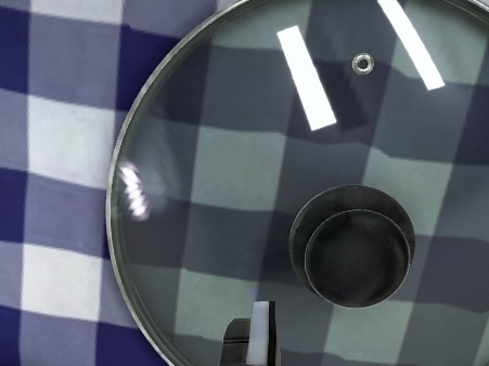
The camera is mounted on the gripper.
- how far is the surface at (368, 200) away from the gripper tips
- 9.6 cm.
- Exercise: find the lateral displacement from the fingertips to the surface at (46, 72).
- Left: 15.1 cm.
- How far ahead of your fingertips is the surface at (46, 72), counting only the way the gripper faces?
- 12.9 cm.
- Homework: given the wrist camera view, must the robot's hand move up or down to point directly at the surface at (46, 72)?
- Up.
